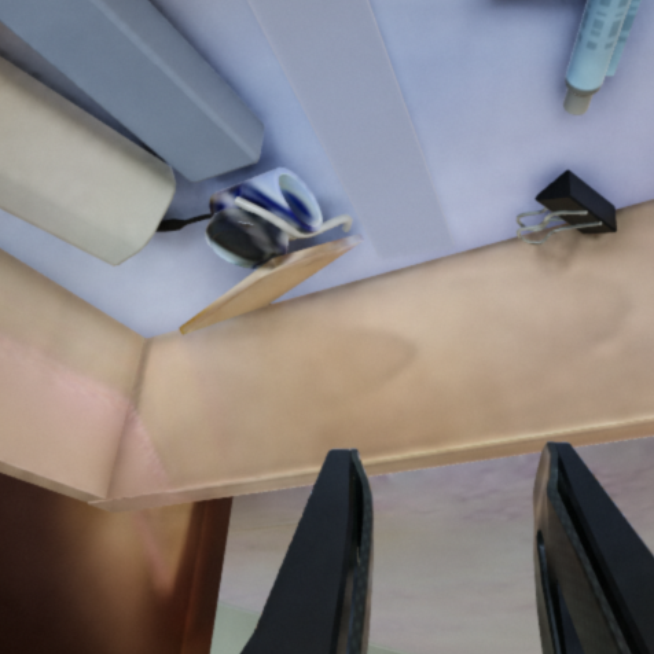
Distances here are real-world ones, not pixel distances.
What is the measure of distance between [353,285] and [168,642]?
157mm

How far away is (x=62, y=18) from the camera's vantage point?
0.529 ft

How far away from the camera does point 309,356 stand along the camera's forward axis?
0.271 m

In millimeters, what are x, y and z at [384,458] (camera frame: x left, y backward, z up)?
(-19, -232, -43)

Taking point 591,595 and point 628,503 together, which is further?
point 628,503

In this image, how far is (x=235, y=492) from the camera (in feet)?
0.900

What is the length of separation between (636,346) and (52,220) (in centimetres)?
17.0

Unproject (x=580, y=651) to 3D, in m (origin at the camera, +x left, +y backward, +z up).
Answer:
(-0.033, -0.090, -0.042)

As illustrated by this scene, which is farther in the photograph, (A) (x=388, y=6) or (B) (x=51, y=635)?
(B) (x=51, y=635)

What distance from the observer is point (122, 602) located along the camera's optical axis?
30.7 centimetres

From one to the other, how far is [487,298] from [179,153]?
0.111 metres

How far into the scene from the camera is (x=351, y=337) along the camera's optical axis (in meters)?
0.264

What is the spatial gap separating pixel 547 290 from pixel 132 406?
184mm

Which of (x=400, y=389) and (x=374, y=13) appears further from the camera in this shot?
(x=400, y=389)

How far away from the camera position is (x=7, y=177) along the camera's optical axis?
186 millimetres

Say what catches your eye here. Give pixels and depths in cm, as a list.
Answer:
- cream elongated block (109, 201): 19.8 cm

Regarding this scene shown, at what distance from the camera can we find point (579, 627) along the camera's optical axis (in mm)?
76

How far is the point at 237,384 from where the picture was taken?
285mm
